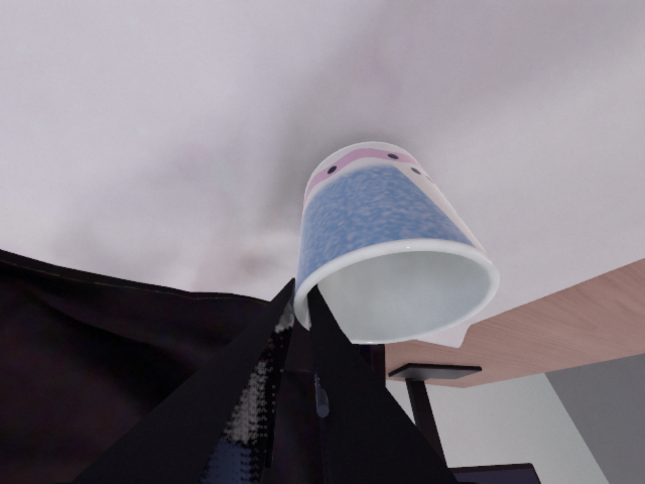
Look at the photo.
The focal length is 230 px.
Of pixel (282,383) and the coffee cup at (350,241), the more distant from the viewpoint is pixel (282,383).
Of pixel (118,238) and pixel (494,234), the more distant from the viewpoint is pixel (494,234).
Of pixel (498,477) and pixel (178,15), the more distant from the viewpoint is pixel (498,477).
